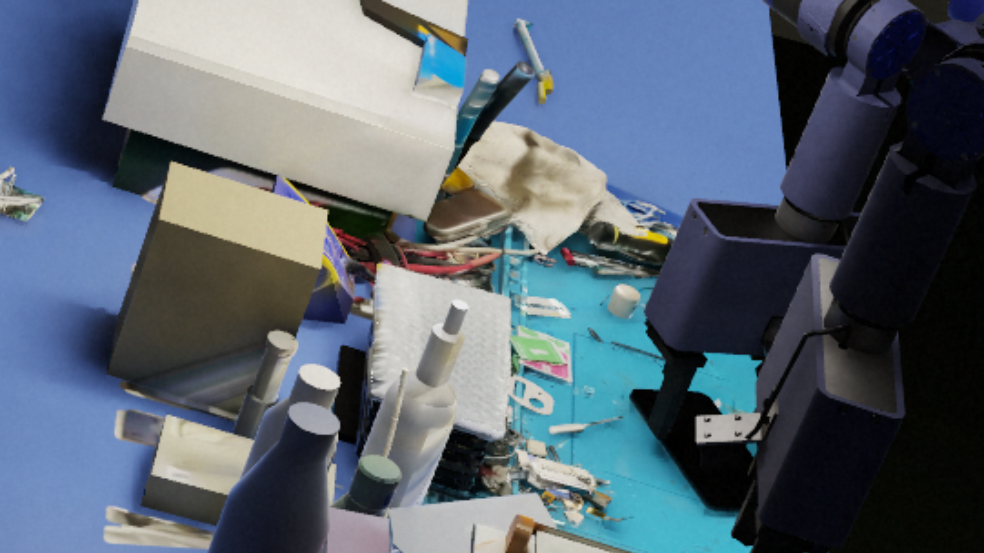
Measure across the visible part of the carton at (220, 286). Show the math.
Physical size ≈ 13.3 cm
Edge pixels: (186, 398), (252, 187)
Size in pixels = √((252 - 186)² + (398 - 187)²) = 221 px
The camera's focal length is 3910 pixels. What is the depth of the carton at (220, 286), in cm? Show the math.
Distance from the camera = focal length · physical size / size in pixels = 3910 · 13.3 / 221 = 235.3 cm
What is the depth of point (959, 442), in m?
4.22
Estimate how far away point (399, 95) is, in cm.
252.8
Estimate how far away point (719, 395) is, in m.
2.58
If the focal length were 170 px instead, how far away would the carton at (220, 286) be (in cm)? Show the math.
Distance from the camera = focal length · physical size / size in pixels = 170 · 13.3 / 221 = 10.2 cm
